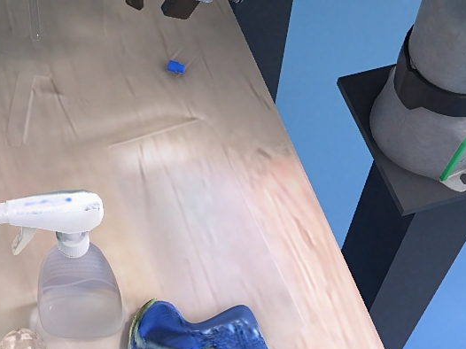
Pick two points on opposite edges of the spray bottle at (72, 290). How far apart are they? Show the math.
Actual size ≈ 7.7 cm
Edge pixels: (37, 293), (118, 288)
Apparent size = sqrt((118 - 37)^2 + (293 - 288)^2) = 81 px
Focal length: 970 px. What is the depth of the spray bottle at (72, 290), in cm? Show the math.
Depth = focal length * actual size / apparent size = 970 * 7.7 / 81 = 92.2 cm
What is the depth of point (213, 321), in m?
0.982
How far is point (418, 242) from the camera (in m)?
1.271
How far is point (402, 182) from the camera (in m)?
1.087
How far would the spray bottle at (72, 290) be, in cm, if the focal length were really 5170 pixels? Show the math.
Depth = focal length * actual size / apparent size = 5170 * 7.7 / 81 = 491.5 cm
